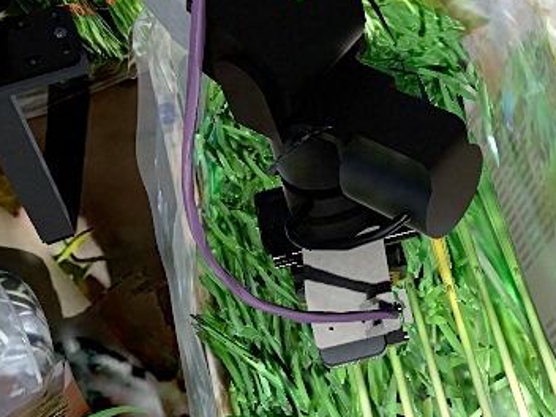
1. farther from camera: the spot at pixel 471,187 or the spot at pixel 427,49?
the spot at pixel 427,49
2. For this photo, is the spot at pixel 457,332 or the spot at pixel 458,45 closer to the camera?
the spot at pixel 457,332
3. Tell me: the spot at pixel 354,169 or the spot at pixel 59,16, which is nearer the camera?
the spot at pixel 354,169
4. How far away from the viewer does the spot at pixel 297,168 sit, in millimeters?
537 millimeters
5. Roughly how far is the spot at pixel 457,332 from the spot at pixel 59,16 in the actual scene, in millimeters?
518 millimeters
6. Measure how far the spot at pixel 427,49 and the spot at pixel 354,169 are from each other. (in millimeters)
433 millimeters
